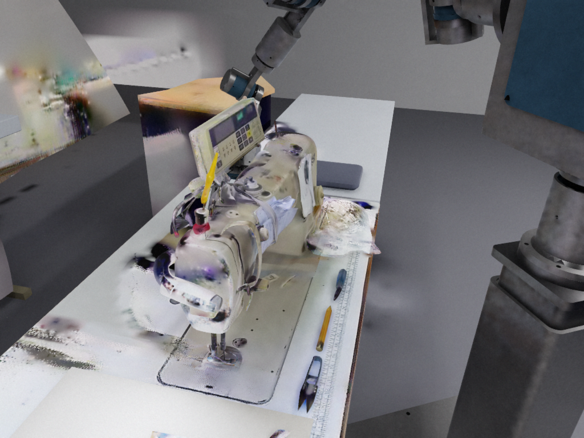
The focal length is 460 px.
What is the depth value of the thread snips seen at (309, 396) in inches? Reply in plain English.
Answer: I'd say 26.5 inches.
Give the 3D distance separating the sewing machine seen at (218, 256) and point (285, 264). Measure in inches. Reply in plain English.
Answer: Roughly 15.6 inches.
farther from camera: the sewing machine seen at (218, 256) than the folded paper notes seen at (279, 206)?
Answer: No
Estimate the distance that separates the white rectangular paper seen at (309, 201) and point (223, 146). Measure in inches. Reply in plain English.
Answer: They're about 8.8 inches apart.
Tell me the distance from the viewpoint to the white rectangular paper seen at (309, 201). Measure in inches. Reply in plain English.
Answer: It's roughly 36.6 inches from the lens.
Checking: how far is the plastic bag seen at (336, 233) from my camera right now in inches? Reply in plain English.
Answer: 41.6 inches from the camera.
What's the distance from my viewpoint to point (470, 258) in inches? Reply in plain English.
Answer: About 96.4 inches from the camera.
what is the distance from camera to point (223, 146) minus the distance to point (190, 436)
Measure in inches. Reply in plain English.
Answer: Just about 7.2 inches.
